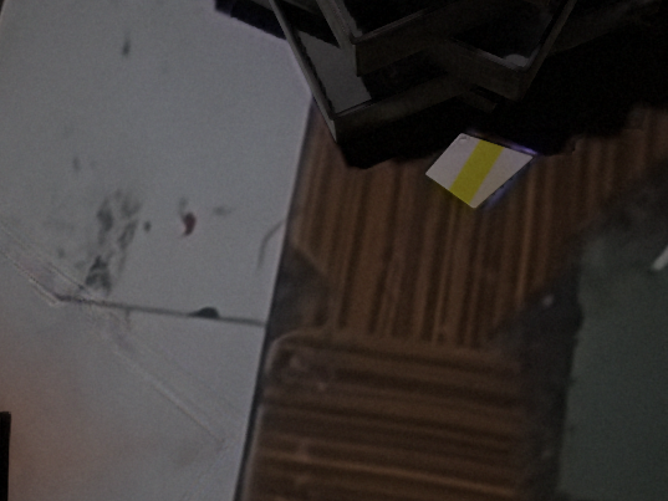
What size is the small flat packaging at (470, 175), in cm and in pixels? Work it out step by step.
Actual span ≈ 7.6 cm
Opposite edges: (454, 194), (497, 144)
Span in pixels = √((497 − 454)² + (194 − 144)²) = 66 px
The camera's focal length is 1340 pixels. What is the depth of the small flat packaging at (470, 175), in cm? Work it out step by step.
Distance from the camera = focal length × actual span / span in pixels = 1340 × 7.6 / 66 = 154.3 cm
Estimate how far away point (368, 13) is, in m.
1.328
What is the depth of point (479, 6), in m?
1.279
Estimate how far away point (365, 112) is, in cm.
139.3
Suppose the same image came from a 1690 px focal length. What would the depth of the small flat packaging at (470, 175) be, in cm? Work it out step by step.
Distance from the camera = focal length × actual span / span in pixels = 1690 × 7.6 / 66 = 194.6 cm
